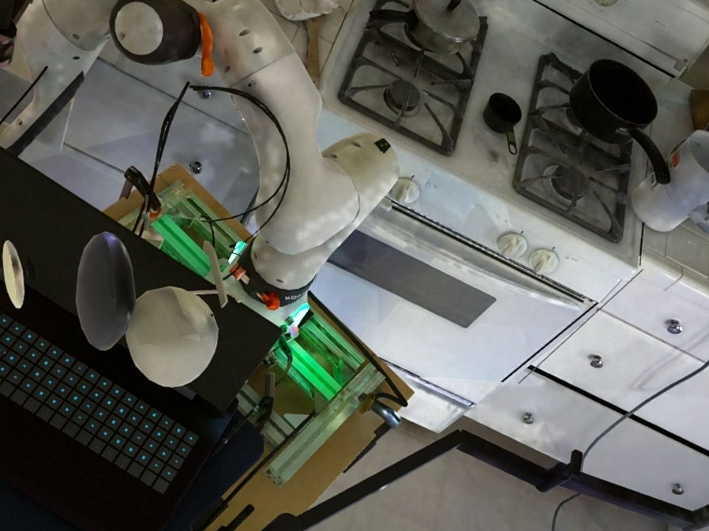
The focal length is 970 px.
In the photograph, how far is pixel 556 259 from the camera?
78.88 inches

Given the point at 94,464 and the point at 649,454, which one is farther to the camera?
the point at 649,454

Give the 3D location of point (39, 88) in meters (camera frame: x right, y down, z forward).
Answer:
(-0.457, -0.257, 1.405)

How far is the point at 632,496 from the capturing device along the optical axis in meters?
1.305

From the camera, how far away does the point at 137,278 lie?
1.139 meters

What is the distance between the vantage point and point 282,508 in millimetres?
1523

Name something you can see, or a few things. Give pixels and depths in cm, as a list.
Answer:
- grate (549, 61): 225.3 cm
- pitcher (689, 177): 195.6 cm
- small black cup (499, 117): 202.4 cm
- black pot (602, 98): 222.0 cm

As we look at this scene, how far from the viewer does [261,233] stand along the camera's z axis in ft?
4.341

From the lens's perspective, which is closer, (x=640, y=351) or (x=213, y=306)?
(x=213, y=306)

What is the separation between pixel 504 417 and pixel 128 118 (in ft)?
4.137

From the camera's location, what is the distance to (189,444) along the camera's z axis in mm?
1262

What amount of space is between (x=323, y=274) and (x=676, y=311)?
0.793 metres

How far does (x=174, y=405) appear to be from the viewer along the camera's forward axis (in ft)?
4.202

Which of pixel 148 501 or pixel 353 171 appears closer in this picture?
pixel 148 501

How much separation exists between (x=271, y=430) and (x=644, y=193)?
1003 millimetres

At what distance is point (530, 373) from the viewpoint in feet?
7.956

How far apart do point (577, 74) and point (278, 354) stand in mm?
1093

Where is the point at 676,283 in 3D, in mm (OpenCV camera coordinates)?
(687, 39, 2070)
